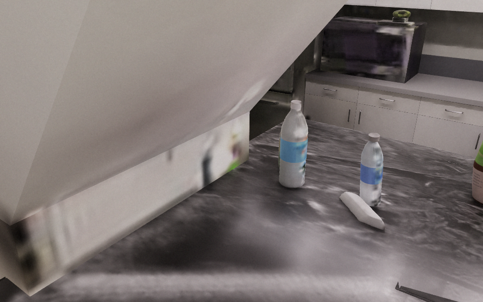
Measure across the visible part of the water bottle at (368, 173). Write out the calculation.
Physical size ~ 5.8 cm
Edge pixels: (360, 173), (382, 174)
Apparent size = sqrt((382 - 360)**2 + (174 - 173)**2) = 22 px
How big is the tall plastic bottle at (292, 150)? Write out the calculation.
Physical size ~ 27.1 cm
Edge pixels: (290, 187), (297, 100)
Apparent size = sqrt((297 - 290)**2 + (187 - 100)**2) = 87 px
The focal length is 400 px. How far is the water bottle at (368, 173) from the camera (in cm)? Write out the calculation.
Depth = focal length * physical size / apparent size = 400 * 5.8 / 22 = 105.5 cm
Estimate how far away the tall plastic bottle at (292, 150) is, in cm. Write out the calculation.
Depth = focal length * physical size / apparent size = 400 * 27.1 / 87 = 124.6 cm
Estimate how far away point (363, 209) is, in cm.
107.1
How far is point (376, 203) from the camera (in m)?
1.138
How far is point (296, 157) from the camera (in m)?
1.179
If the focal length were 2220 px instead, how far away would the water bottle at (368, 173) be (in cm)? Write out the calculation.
Depth = focal length * physical size / apparent size = 2220 * 5.8 / 22 = 585.3 cm
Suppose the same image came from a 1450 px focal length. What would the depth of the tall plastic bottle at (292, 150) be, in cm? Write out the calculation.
Depth = focal length * physical size / apparent size = 1450 * 27.1 / 87 = 451.7 cm
